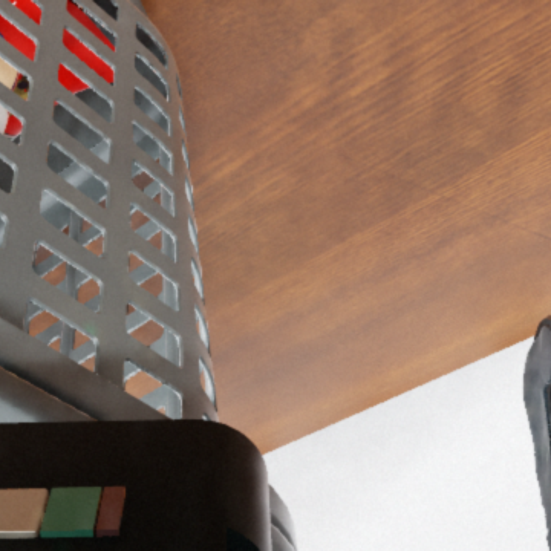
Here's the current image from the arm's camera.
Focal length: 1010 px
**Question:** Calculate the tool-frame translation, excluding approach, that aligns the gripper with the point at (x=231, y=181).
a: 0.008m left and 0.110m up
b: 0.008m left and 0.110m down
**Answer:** b

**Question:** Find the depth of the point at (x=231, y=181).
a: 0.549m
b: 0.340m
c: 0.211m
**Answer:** a

